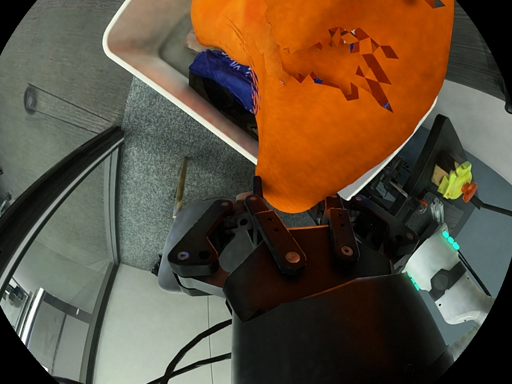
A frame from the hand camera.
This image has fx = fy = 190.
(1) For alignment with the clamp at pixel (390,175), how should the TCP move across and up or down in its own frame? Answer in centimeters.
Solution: right 25.0 and down 4.2
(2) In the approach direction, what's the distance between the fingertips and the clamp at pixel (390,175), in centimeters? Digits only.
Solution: 12.4
